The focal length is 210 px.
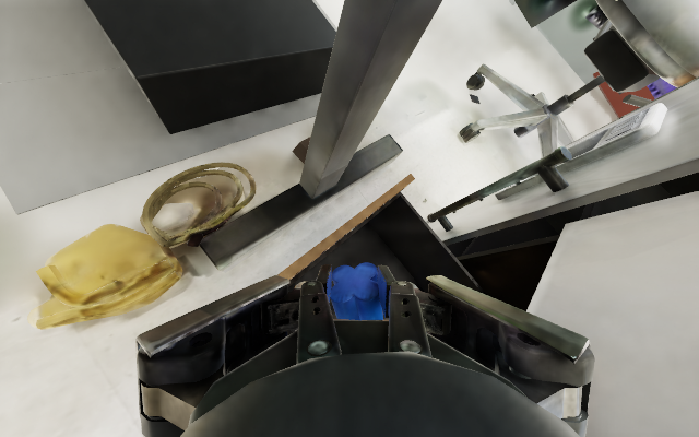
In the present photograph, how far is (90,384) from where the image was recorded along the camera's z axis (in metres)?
0.341

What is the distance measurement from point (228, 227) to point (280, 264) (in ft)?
0.454

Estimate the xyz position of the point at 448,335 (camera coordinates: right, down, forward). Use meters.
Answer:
(0.049, 0.058, 0.106)

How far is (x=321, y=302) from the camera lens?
8.6cm

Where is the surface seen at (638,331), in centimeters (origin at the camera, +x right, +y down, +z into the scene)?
(13.4, 5.3, 10.0)

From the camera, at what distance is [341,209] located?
1.945 feet

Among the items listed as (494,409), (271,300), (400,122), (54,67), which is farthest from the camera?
(400,122)

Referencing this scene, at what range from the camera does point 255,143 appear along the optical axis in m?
0.569

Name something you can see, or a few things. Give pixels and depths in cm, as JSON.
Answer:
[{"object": "gray cabinet door", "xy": [567, 174], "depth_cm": 26.1}]

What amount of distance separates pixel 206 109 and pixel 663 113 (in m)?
0.745

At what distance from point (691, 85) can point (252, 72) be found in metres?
0.719

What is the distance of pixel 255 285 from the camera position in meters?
0.102

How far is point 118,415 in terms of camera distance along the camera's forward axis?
341mm

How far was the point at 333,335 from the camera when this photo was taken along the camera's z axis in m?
0.065

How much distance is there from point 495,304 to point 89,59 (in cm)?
87.3

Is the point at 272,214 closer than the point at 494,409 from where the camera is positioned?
No

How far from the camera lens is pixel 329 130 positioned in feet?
1.013

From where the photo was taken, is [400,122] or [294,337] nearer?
[294,337]
